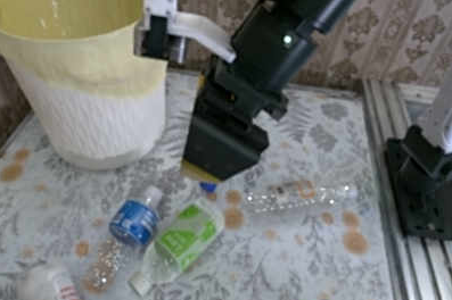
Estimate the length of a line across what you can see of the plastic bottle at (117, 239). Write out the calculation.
True span ≈ 5.7 cm
Endpoints: (104, 231), (137, 253)
Apparent span = √((137 − 104)² + (253 − 231)²) = 40 px
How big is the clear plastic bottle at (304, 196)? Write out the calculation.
True span ≈ 16.8 cm
Endpoints: (249, 206), (347, 190)
Apparent span = √((347 − 249)² + (206 − 190)²) = 99 px
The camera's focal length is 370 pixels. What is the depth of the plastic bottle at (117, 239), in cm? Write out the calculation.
Distance from the camera = focal length × true span / apparent span = 370 × 5.7 / 40 = 52.7 cm
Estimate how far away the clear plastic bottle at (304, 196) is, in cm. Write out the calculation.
Distance from the camera = focal length × true span / apparent span = 370 × 16.8 / 99 = 62.8 cm
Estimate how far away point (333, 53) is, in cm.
86.8
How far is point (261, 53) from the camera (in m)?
0.265
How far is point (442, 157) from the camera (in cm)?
52.2
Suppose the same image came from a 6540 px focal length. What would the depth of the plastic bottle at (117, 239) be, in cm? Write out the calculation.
Distance from the camera = focal length × true span / apparent span = 6540 × 5.7 / 40 = 932.0 cm
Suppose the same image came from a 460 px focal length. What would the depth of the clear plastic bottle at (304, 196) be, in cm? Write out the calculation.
Distance from the camera = focal length × true span / apparent span = 460 × 16.8 / 99 = 78.1 cm
